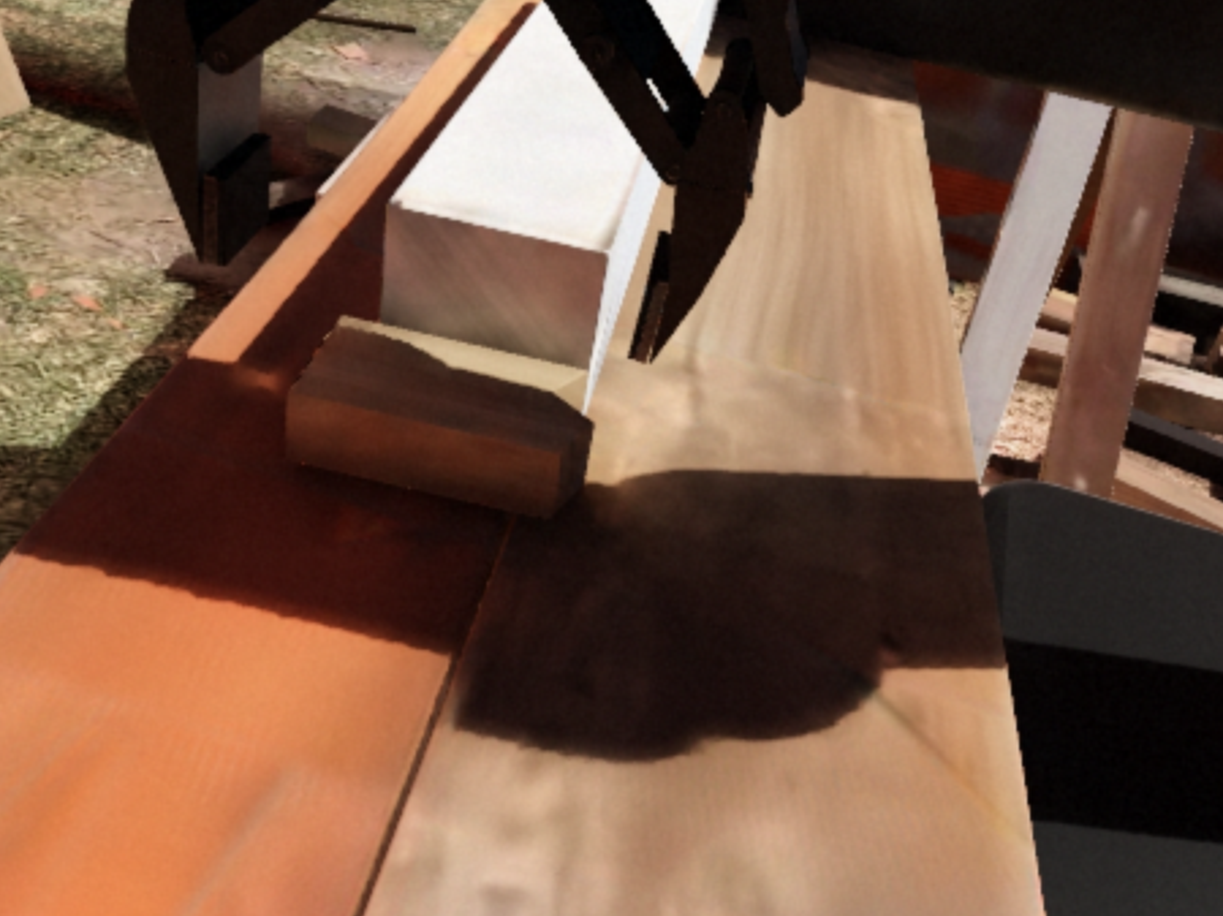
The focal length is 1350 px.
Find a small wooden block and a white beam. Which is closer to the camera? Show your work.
Small wooden block: at (509, 417), depth ≈ 32.2 cm
White beam: at (572, 186), depth ≈ 35.9 cm
Comparison: 32.2 < 35.9
Closer to the camera: small wooden block
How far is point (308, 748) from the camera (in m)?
0.255
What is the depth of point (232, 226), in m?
0.298
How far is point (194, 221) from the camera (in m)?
0.292
